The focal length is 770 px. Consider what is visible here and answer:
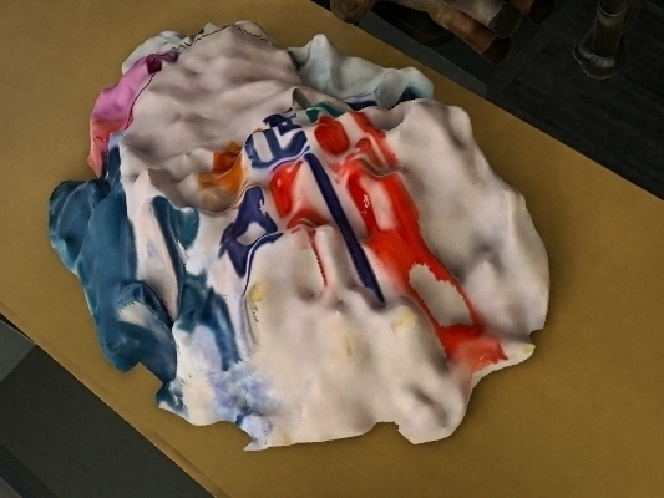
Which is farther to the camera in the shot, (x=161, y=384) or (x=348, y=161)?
(x=161, y=384)

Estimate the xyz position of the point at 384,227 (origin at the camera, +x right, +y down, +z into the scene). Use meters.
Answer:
(0.041, -0.017, 0.609)

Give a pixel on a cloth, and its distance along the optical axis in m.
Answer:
[131, 260], 0.666 m

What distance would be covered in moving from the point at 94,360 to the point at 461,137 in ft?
1.250

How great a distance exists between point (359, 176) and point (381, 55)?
10.09 inches

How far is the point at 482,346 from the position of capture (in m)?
0.650

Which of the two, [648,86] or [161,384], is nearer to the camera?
[161,384]

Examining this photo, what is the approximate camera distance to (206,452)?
660 millimetres

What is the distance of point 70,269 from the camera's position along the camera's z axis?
2.419 feet

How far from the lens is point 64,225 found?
0.744 meters

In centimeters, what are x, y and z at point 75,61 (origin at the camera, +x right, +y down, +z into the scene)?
(-27.8, -20.3, 83.8)

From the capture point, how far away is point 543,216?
2.365 feet

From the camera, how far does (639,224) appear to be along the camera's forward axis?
27.93 inches

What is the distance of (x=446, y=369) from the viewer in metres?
0.644

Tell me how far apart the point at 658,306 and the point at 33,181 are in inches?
23.99

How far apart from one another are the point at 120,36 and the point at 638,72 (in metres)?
1.204

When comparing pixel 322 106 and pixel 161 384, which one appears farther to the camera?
pixel 161 384

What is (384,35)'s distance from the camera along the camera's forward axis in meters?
1.653
